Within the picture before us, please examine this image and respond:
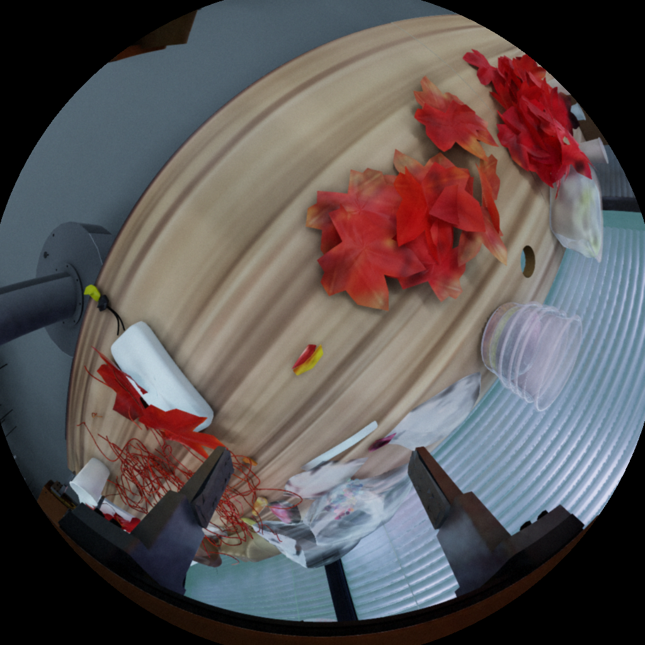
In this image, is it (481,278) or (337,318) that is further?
(481,278)

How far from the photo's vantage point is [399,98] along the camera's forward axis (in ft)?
0.634

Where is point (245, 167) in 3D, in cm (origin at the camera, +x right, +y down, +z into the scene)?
(-8.1, -16.3, 19.8)

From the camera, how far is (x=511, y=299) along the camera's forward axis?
0.302 meters

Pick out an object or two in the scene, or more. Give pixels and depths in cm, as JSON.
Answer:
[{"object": "red-yellow scrap", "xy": [303, 366], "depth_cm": 26.2}, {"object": "maple leaf", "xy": [351, 269], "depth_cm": 22.4}]

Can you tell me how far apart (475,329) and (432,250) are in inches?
6.70

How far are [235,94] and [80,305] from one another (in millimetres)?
1146

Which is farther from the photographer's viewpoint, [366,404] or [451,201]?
[366,404]

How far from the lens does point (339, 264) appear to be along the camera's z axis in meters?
0.223

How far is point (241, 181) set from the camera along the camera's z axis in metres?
0.202

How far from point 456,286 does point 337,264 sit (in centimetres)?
14.2

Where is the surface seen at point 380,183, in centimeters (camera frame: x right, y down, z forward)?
(6.0, -14.4, 20.6)

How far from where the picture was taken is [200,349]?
0.241 m

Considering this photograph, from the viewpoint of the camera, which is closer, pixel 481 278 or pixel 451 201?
pixel 451 201

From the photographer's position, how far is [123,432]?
249 millimetres

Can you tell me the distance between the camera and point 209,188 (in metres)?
0.197

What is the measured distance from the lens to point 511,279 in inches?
11.49

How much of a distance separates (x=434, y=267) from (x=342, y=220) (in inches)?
4.30
